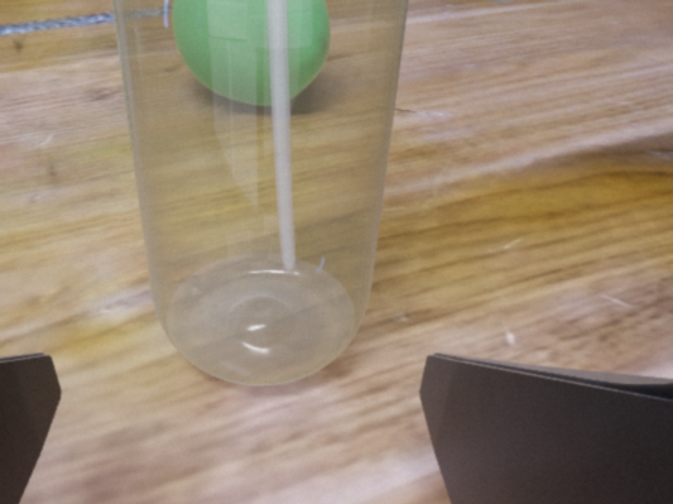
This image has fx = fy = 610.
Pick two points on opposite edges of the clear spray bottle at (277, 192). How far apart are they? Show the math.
Physical size ≈ 5.3 cm
Opposite edges: (137, 192), (383, 192)
Apparent size = 383 - 137 = 246 px
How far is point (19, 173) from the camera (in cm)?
24.2
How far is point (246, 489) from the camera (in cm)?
13.5
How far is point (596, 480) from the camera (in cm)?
6.2
